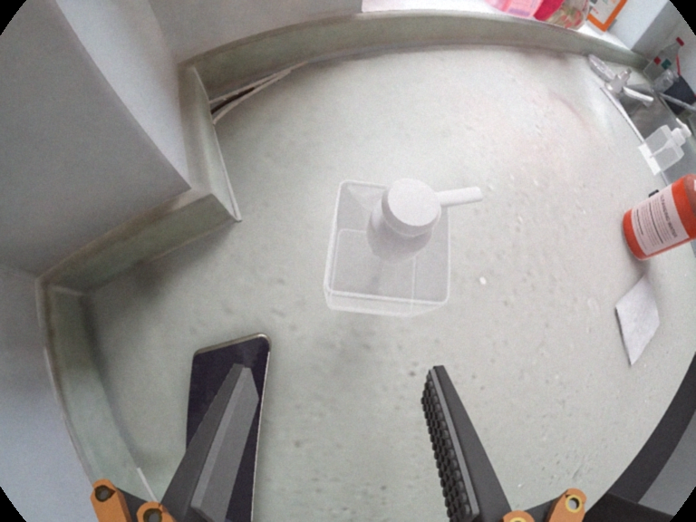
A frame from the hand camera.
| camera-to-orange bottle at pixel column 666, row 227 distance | 16.9 cm |
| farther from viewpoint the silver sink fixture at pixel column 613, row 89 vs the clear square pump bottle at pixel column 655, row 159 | The silver sink fixture |
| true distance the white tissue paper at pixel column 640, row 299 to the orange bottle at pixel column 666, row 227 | 9.4 cm |
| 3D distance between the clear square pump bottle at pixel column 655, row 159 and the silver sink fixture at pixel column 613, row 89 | 18.7 cm |
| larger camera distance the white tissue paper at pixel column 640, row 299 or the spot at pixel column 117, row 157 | The white tissue paper at pixel column 640, row 299 |
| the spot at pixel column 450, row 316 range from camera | 20.6 cm |
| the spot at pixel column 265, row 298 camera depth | 20.4 cm |
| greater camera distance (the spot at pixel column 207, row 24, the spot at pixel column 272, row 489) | The spot at pixel column 207, row 24 |
